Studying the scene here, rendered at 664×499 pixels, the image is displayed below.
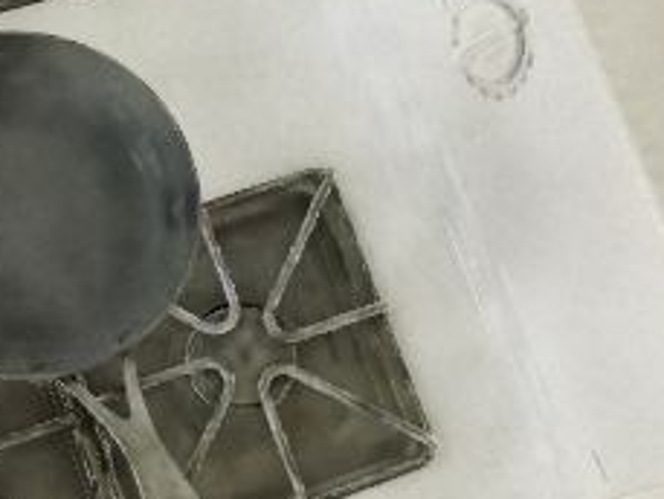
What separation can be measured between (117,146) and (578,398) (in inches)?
12.55

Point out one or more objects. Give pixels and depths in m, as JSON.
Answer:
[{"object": "frying pan", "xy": [21, 169], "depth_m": 0.959}]

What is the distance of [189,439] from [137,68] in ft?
0.85

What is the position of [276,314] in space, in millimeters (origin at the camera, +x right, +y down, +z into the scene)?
(-38, 45, 1097)

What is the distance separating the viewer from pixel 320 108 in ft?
3.70

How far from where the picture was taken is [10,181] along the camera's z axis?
955 millimetres

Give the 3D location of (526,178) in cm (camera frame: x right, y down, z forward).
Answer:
(11.4, -4.2, 94.1)

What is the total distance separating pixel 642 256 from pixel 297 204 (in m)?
0.32

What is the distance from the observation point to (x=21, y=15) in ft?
3.58

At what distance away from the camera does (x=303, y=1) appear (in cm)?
114.4

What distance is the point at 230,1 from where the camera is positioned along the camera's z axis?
1130 mm

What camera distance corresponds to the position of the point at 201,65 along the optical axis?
1114mm

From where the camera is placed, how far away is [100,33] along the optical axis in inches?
43.34

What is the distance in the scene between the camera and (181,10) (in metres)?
1.12
